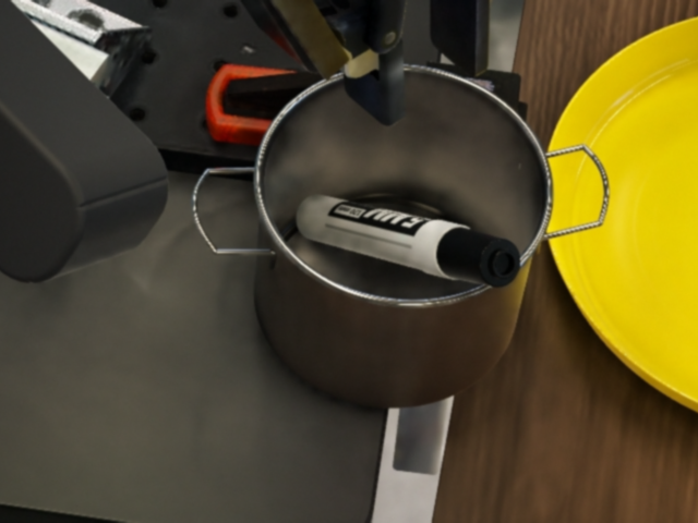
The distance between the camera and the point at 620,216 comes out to 1203 millimeters.
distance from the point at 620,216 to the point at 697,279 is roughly 37 millimeters
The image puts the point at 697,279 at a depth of 1188 millimeters.
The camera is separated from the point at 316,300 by 1078 millimeters.
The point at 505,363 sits 1170 millimeters from the camera.
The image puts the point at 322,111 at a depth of 1116 millimeters.
